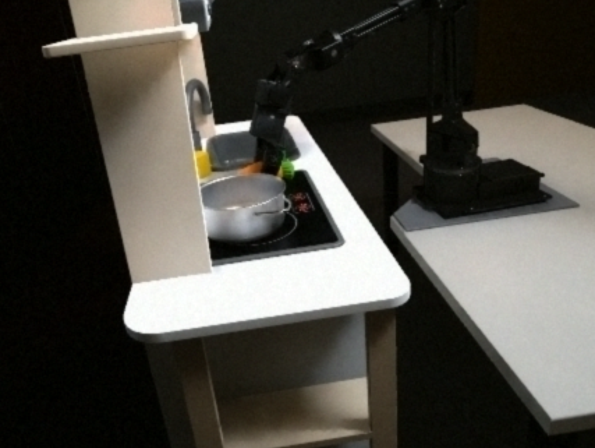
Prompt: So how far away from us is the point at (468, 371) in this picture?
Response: About 1.165 m

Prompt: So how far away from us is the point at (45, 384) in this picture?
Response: About 1.212 m

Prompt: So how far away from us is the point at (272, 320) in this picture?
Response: About 0.479 m

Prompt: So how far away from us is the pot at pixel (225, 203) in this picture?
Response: About 0.687 m

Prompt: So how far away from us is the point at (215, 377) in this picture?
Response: About 0.623 m

